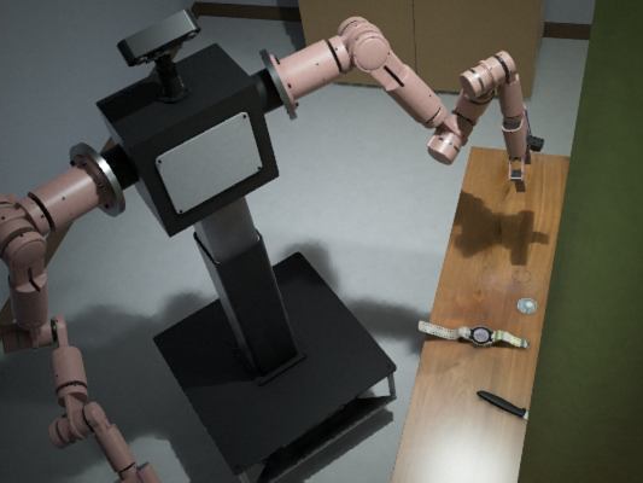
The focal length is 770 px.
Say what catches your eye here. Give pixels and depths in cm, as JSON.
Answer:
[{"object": "white strap watch", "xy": [480, 339], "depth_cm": 181.4}, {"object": "black handled knife", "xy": [496, 402], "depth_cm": 171.4}]

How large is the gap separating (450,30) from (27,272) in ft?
7.239

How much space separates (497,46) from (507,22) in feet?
0.409

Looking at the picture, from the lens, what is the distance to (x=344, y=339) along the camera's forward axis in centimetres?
237.9

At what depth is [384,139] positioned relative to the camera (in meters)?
3.352

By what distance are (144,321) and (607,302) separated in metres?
2.298

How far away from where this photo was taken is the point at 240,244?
6.217 ft

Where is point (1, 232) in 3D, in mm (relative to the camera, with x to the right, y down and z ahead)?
(-599, -17, 1438)

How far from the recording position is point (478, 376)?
1775 mm

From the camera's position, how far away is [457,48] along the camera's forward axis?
3.227 metres

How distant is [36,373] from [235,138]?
1.650 meters

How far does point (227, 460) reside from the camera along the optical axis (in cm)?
218.3

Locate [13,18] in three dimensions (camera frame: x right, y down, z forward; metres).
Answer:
(-1.117, -0.808, 2.788)

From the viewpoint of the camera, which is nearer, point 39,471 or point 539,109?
point 39,471

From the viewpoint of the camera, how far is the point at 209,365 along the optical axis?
2.388 m

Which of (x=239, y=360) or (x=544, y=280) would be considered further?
(x=239, y=360)

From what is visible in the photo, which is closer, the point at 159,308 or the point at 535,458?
the point at 535,458

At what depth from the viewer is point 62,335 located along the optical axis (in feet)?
5.479
